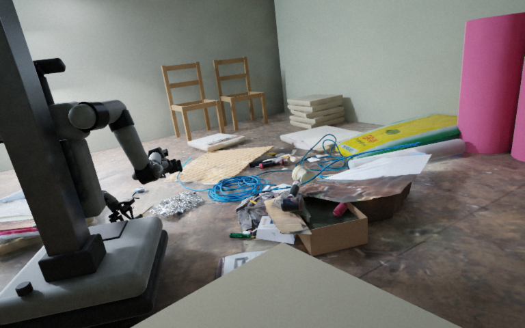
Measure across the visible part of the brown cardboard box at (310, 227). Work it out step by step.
Physical size ≈ 39.4 cm
Edge pixels: (276, 226), (367, 231)
Size in the image = √((367 − 276)² + (231 − 226)²) = 91 px
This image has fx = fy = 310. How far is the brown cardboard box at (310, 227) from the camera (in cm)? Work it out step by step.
Distance from the camera = focal length × physical size / size in the image = 310 × 39.4 / 91 = 134.2 cm
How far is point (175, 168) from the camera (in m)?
1.649
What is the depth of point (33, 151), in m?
0.896
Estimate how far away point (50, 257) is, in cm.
98.9
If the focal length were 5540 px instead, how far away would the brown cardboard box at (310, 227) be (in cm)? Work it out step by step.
Distance from the camera = focal length × physical size / size in the image = 5540 × 39.4 / 91 = 2398.6 cm
